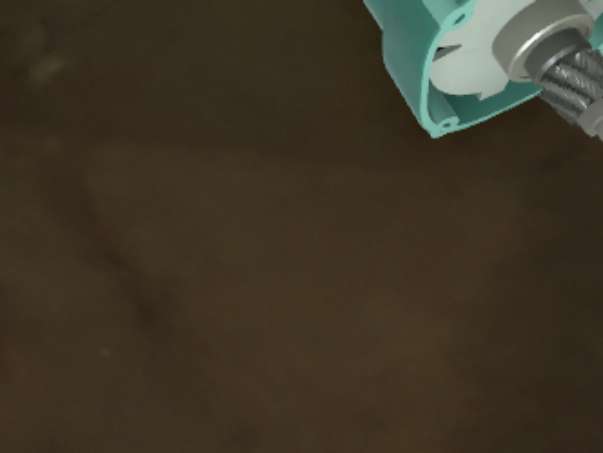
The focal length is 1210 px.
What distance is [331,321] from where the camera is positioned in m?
0.325

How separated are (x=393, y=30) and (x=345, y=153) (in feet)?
0.160

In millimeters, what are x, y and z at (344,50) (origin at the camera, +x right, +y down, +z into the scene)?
(13, -52, 355)

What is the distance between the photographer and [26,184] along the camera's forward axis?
1.120 feet

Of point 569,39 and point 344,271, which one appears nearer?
point 569,39

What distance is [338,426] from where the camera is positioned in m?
0.314

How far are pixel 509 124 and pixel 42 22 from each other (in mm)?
142

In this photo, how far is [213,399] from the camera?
0.318m

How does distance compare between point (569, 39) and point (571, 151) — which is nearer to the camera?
point (569, 39)

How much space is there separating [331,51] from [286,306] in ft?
0.260

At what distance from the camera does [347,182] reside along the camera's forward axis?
0.339 meters

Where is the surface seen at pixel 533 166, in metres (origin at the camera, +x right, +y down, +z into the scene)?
(0.065, -0.017, 0.340)

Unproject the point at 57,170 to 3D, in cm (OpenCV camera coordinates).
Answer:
(-7.0, -1.6, 34.3)

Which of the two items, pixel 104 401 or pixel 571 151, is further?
pixel 571 151

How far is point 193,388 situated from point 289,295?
36 millimetres

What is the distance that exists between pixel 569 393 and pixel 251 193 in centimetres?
10.1

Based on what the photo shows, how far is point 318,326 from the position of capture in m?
0.324

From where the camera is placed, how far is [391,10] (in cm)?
30.0

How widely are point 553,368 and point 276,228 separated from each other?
3.25 inches

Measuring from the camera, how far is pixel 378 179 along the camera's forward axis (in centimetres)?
33.9

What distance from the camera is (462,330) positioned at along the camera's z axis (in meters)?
0.323
